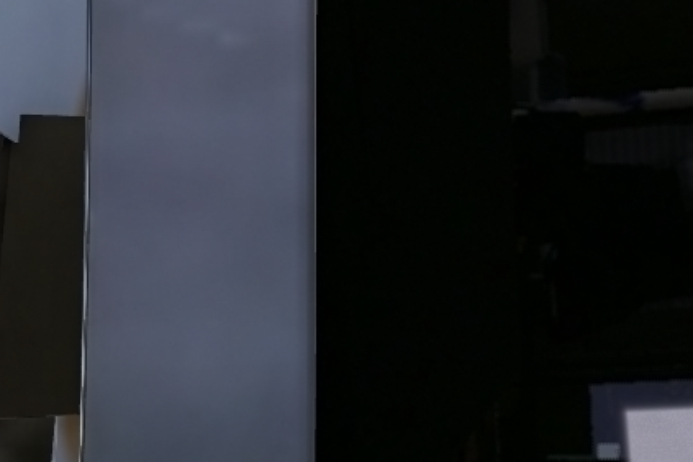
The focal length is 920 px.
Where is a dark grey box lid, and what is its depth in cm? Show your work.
Pixel: (194, 79)
Opposite edges: (83, 227), (316, 228)
Size in pixels = √((316 − 83)² + (228 − 227)²) = 233 px
Actual size ≈ 3.1 cm
Distance from the camera = focal length × actual size ÷ size in pixels = 920 × 3.1 ÷ 233 = 12.2 cm
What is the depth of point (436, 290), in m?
0.408
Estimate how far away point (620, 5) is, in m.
0.378
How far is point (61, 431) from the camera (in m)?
0.227
